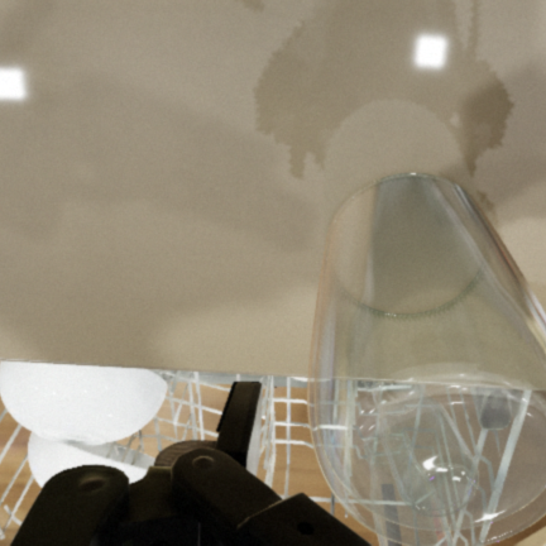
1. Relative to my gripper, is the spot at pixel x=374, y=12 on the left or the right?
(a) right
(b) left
(b) left
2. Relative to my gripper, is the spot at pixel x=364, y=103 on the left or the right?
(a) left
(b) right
(a) left
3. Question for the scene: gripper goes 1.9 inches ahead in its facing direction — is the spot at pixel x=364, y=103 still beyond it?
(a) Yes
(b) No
(a) Yes
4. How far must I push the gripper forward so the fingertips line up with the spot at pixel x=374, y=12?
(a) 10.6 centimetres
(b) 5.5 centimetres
(b) 5.5 centimetres
